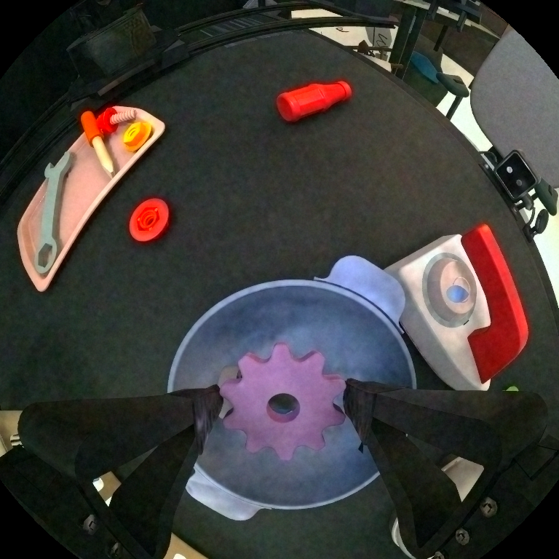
[request] The toy nut at column 130, row 137 vs the toy wrench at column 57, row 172, closer to tool tip?
[reply] toy nut
[request] In gripper coordinates, how is the toy screwdriver offset from the fingertips? [inches]
[reply] 8.2 left, 7.7 up and 3.8 forward
[request] Teleop check: in the wrist view, should I jog up or down to line up with the toy screw at column 108, row 121, and how far? [inches]
[reply] 8.7 up
[request] Where does the red ring at column 157, row 206 lie vertically with respect to the gripper's line of approach, according to the wrist camera? [inches]
[reply] 3.9 up
[request] Using the camera on my hand, how far up or down is the red toy bottle from where I point? [inches]
[reply] 8.4 up
[request] Teleop check — nudging the hand 9.6 inches forward, would it still be short of the toy screw at column 108, row 121? Reply YES or NO.
[reply] NO.
[request] Lateral offset, tool tip to the red ring at column 157, row 206? [inches]
[reply] 3.8 left
